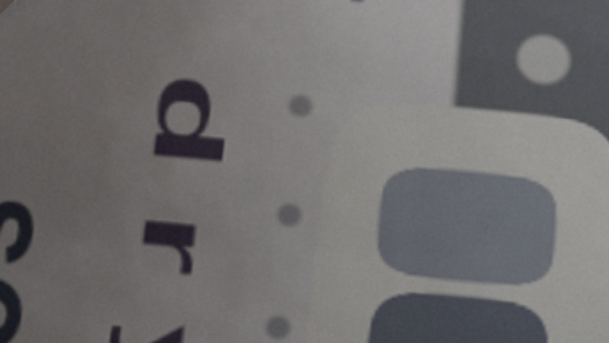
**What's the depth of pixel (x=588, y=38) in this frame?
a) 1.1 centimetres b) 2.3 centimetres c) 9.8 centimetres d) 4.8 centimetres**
d

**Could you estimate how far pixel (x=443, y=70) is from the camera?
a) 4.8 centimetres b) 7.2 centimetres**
a

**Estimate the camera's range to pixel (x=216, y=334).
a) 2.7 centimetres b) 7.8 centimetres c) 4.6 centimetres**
c

